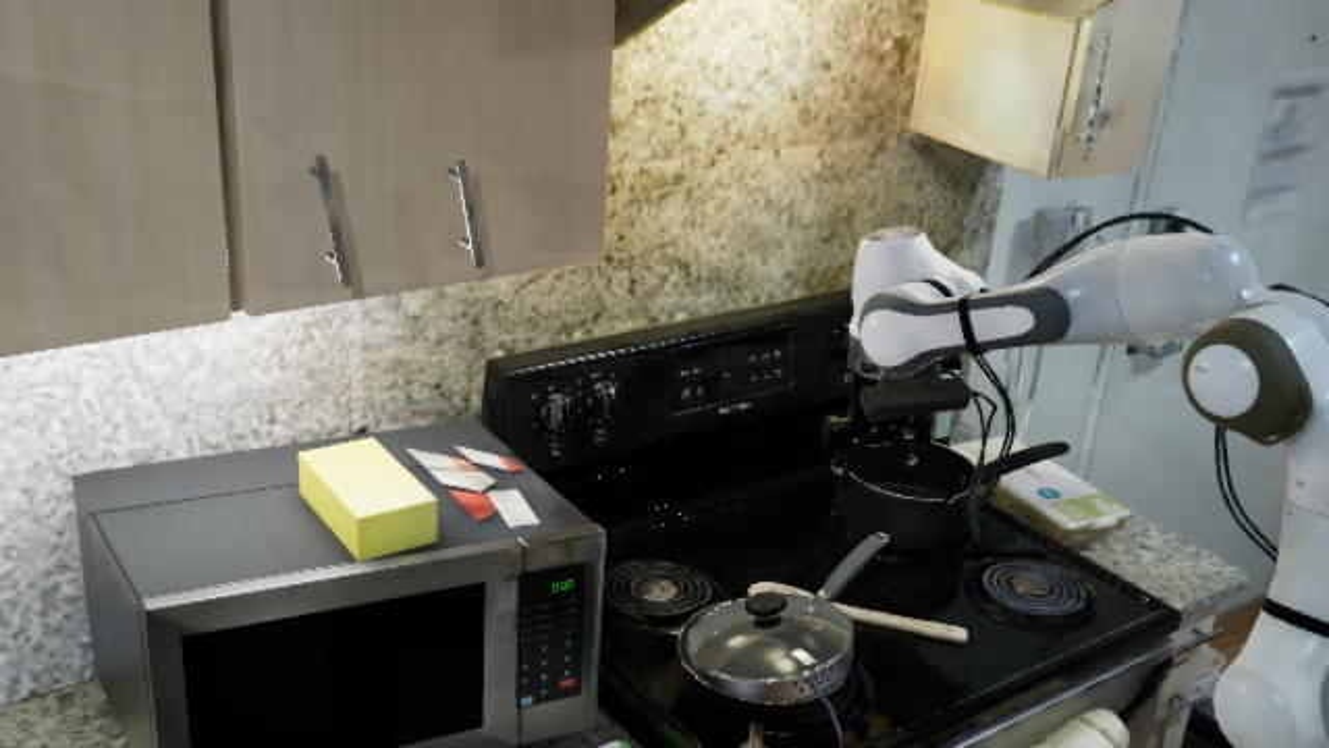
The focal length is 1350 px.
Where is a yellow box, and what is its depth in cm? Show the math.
Position in the image: (364, 493)
Opposite edges: (330, 529), (402, 467)
Span in pixels = √((402 - 330)² + (529 - 467)²) = 95 px
Actual span ≈ 10.4 cm
Distance from the camera = focal length × actual span / span in pixels = 1350 × 10.4 / 95 = 147.8 cm
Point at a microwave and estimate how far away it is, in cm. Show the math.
Position in the image: (441, 649)
Opposite edges: (104, 647), (601, 590)
Span in pixels = √((601 - 104)² + (647 - 590)²) = 500 px
Actual span ≈ 55.4 cm
Distance from the camera = focal length × actual span / span in pixels = 1350 × 55.4 / 500 = 149.6 cm
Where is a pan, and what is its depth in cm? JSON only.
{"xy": [761, 707], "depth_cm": 155.9}
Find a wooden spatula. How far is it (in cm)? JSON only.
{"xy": [852, 611], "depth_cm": 182.4}
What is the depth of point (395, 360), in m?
1.78
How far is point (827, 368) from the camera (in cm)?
211.6
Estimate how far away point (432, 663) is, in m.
1.50
